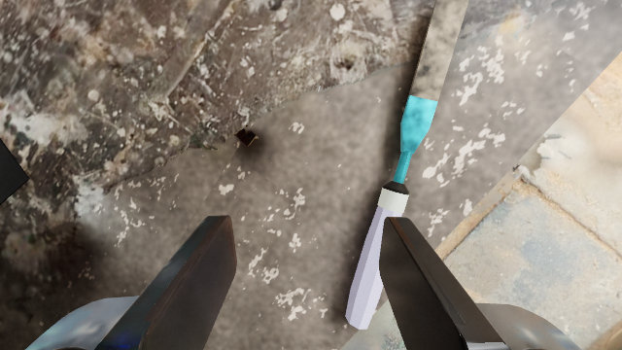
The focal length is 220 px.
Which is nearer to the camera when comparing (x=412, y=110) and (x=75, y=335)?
(x=75, y=335)

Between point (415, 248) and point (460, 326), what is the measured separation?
18 millimetres

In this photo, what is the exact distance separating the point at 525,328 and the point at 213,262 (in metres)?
0.06

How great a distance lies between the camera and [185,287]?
0.04m

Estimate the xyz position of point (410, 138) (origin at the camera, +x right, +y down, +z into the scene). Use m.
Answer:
(0.073, -0.027, 0.162)

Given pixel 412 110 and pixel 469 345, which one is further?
pixel 412 110

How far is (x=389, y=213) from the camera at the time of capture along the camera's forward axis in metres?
0.16

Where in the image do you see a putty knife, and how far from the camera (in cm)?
(447, 31), 15.5 cm

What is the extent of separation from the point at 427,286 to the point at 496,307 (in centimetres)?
1.2

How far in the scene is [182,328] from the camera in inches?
1.64

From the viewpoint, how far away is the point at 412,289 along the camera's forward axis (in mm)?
48

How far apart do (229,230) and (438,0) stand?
0.20 meters

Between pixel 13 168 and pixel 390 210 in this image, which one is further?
pixel 13 168

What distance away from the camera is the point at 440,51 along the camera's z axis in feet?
0.51

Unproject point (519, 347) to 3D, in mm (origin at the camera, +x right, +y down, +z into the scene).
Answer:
(31, 26, 33)

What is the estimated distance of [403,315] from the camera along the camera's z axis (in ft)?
0.17

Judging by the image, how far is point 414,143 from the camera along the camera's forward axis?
16.2 centimetres

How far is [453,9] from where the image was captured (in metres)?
0.15
